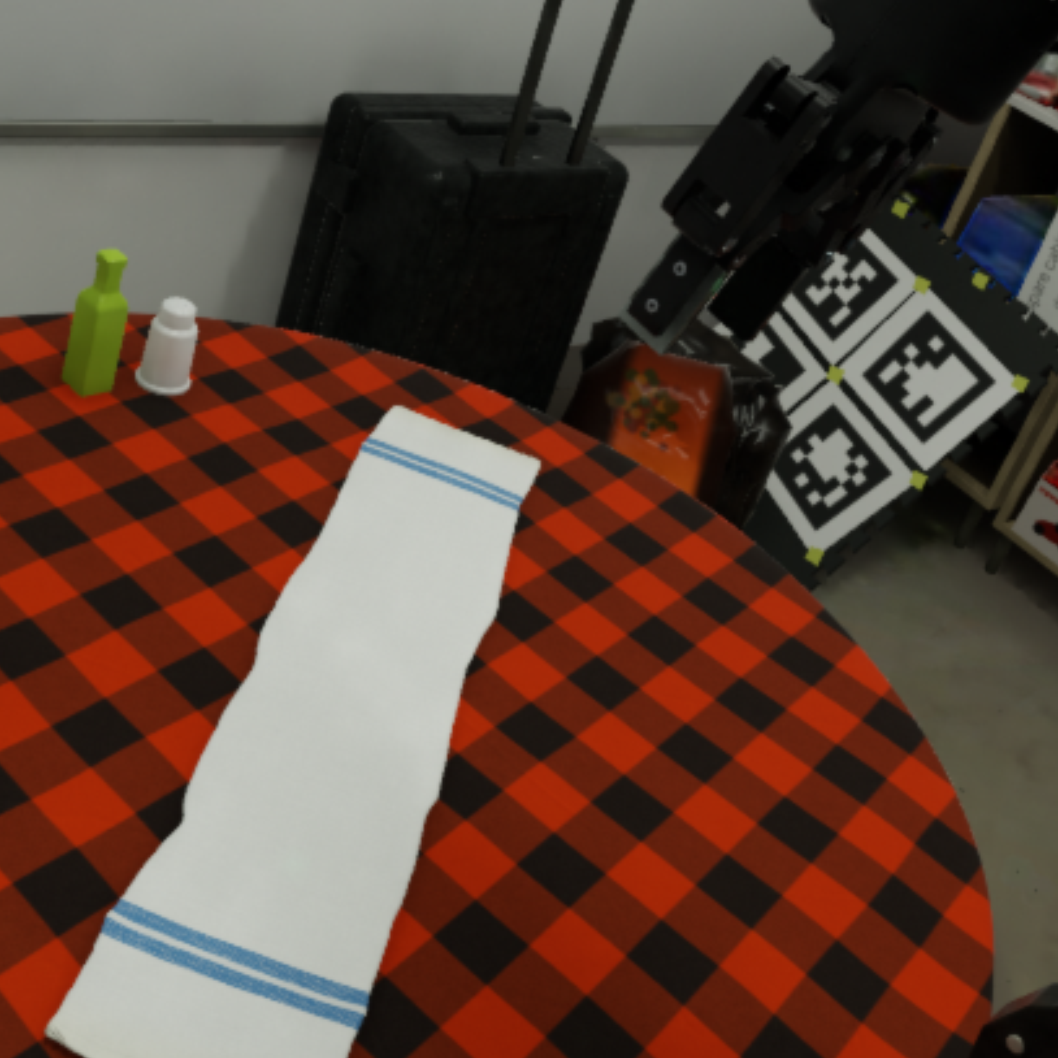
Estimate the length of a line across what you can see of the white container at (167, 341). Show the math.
True size ≈ 8.0 cm
Opposite edges: (160, 394), (175, 296)
Apparent size = sqrt((175 - 160)^2 + (394 - 296)^2) = 99 px
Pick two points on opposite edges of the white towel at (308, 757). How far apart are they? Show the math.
True size ≈ 13.7 cm
Opposite edges: (223, 712), (423, 819)
Apparent size = sqrt((423 - 223)^2 + (819 - 712)^2) = 227 px
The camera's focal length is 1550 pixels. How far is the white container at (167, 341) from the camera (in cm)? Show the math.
Depth = focal length * true size / apparent size = 1550 * 8.0 / 99 = 125.3 cm
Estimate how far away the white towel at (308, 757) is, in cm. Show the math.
Depth = focal length * true size / apparent size = 1550 * 13.7 / 227 = 93.5 cm
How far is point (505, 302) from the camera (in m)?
2.31
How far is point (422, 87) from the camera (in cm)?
239.8
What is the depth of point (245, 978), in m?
0.78
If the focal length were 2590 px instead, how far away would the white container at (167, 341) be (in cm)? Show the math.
Depth = focal length * true size / apparent size = 2590 * 8.0 / 99 = 209.3 cm
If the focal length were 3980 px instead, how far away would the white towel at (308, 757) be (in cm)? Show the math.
Depth = focal length * true size / apparent size = 3980 * 13.7 / 227 = 240.2 cm
